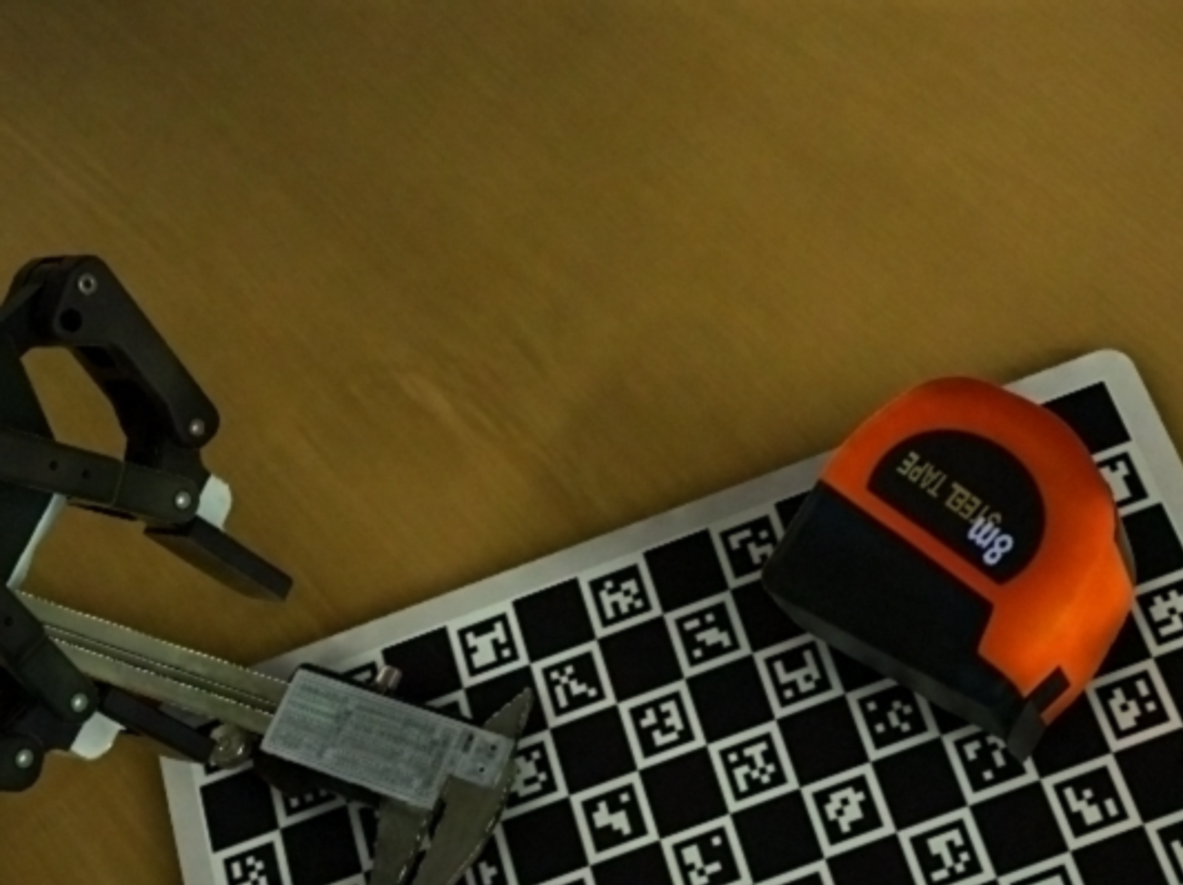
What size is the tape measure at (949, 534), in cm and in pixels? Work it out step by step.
Actual span ≈ 8.7 cm
Edge pixels: (830, 460), (1116, 638)
Span in pixels = √((1116 - 830)² + (638 - 460)²) = 337 px
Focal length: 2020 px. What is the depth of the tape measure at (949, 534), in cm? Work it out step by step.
Distance = focal length · actual span / span in pixels = 2020 · 8.7 / 337 = 52.1 cm
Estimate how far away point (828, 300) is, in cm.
60.9
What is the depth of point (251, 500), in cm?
61.5
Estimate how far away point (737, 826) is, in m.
0.538
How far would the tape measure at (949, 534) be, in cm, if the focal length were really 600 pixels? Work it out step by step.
Distance = focal length · actual span / span in pixels = 600 · 8.7 / 337 = 15.5 cm
